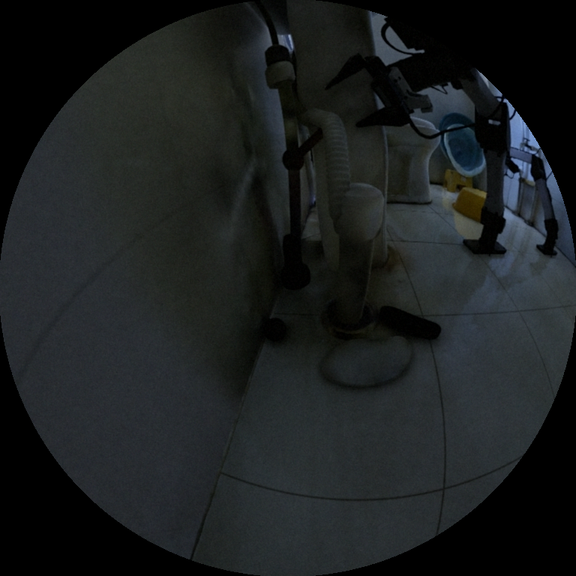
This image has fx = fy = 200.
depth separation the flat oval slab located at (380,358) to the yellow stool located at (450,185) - 661 mm
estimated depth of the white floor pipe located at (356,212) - 197 mm
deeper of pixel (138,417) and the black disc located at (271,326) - the black disc located at (271,326)
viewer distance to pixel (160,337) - 135 mm
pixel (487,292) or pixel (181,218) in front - pixel (181,218)
